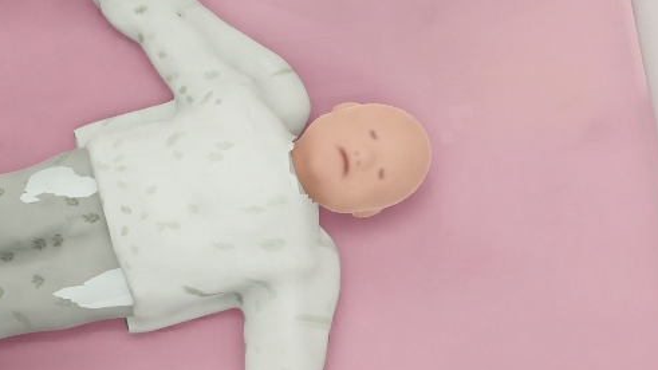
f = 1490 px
As the crow flies, the baby doll at (337, 150) to the surface at (631, 0) is 0.40 m.
Looking through the camera, the surface at (315, 236) is about 1.38 m away.
The camera is separated from the baby doll at (337, 150) by 1.35 m.
A straight line from the surface at (278, 164) to the surface at (216, 156) would be 0.06 m long.
The surface at (185, 294) lies at roughly 1.33 m from the camera.
The surface at (631, 0) appears at a camera distance of 1.54 m.
The surface at (154, 267) has a depth from the camera of 1.32 m.
The Euclidean distance from the surface at (154, 267) to the surface at (365, 106) measures 0.25 m.
